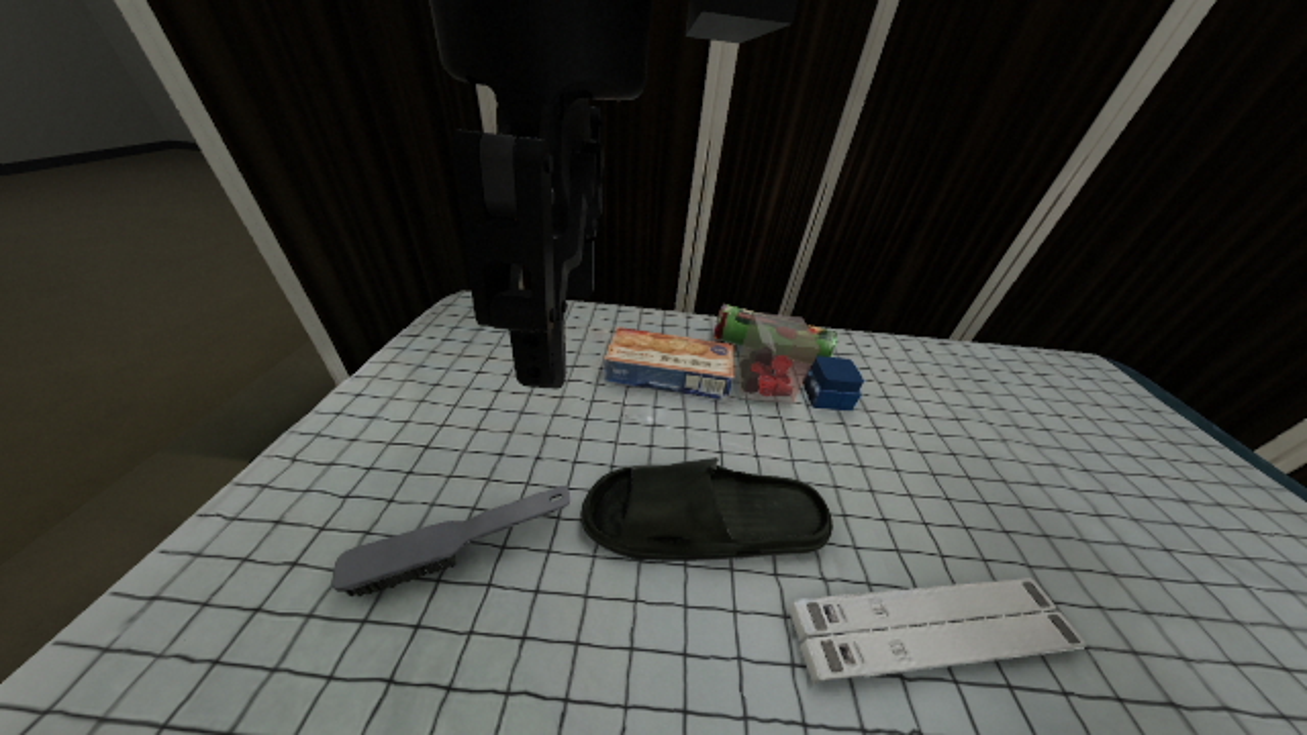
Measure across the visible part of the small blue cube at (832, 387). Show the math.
Actual size ≈ 8.1 cm
Opposite edges: (830, 409), (835, 357)
Apparent size = √((835 − 830)² + (409 − 357)²) = 52 px
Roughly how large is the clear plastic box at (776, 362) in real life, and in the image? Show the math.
Actual size ≈ 13.3 cm
Opposite edges: (772, 401), (782, 314)
Apparent size = √((782 − 772)² + (401 − 314)²) = 88 px
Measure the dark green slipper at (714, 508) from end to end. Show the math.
Actual size ≈ 27.3 cm
Opposite edges: (580, 517), (824, 502)
Apparent size = √((824 − 580)² + (517 − 502)²) = 244 px
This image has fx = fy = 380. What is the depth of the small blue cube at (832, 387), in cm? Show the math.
Depth = focal length × actual size / apparent size = 380 × 8.1 / 52 = 59.2 cm
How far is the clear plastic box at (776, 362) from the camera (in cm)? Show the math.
Depth = focal length × actual size / apparent size = 380 × 13.3 / 88 = 57.4 cm
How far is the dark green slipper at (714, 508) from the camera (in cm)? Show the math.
Depth = focal length × actual size / apparent size = 380 × 27.3 / 244 = 42.5 cm
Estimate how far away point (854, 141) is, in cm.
103.8
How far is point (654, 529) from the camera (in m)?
0.378
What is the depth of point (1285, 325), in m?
0.646
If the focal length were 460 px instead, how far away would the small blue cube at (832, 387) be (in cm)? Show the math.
Depth = focal length × actual size / apparent size = 460 × 8.1 / 52 = 71.7 cm
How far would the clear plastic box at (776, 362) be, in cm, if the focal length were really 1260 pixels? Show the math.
Depth = focal length × actual size / apparent size = 1260 × 13.3 / 88 = 190.4 cm
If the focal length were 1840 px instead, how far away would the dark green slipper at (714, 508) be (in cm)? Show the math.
Depth = focal length × actual size / apparent size = 1840 × 27.3 / 244 = 205.9 cm
